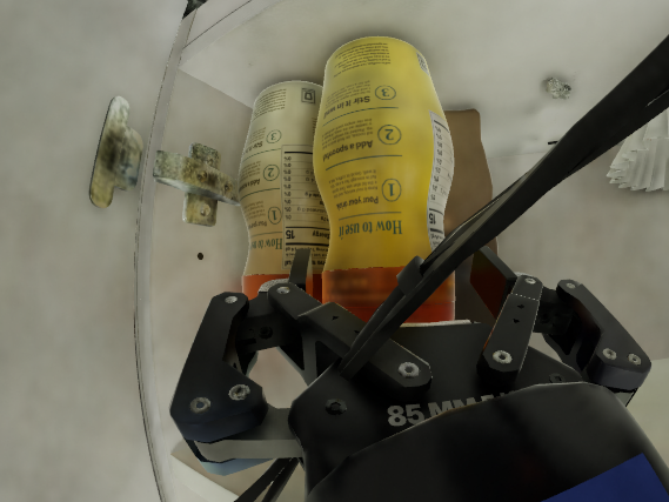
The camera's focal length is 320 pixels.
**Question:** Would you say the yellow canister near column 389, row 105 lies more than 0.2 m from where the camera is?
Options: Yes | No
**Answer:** No

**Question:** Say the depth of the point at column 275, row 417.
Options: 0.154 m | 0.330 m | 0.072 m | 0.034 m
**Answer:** 0.072 m

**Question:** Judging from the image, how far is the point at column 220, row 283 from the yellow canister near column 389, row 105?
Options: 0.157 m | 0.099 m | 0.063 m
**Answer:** 0.157 m

